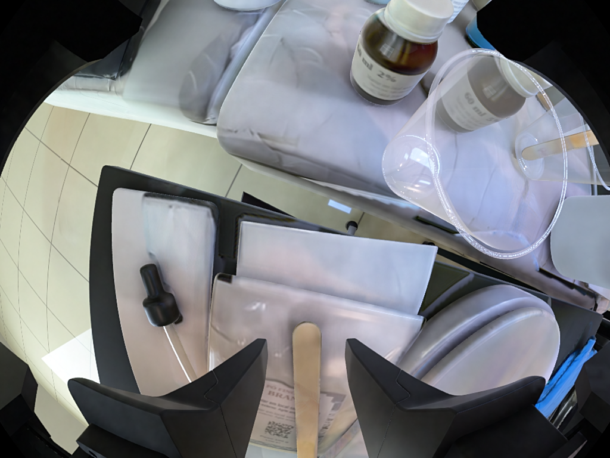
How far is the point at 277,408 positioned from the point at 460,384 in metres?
0.11

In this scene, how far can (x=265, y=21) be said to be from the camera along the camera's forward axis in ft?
0.56

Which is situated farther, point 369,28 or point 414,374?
point 414,374

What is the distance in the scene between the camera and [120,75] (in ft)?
0.49

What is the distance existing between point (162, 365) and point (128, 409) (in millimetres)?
141

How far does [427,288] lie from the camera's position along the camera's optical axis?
0.13 m

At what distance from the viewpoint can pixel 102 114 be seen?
0.868ft

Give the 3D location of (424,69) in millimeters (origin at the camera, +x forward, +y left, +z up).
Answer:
(97, -60, 80)

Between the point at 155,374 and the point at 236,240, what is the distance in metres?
0.12

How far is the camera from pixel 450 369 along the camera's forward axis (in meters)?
0.10

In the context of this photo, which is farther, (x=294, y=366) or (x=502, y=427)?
(x=294, y=366)

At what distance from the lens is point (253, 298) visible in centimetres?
12.1

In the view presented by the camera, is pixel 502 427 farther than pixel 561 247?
No

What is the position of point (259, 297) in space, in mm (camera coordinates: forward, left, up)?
(121, 23, -34)

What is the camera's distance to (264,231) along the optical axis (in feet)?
0.41

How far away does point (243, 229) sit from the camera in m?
0.13

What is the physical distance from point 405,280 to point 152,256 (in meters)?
0.14
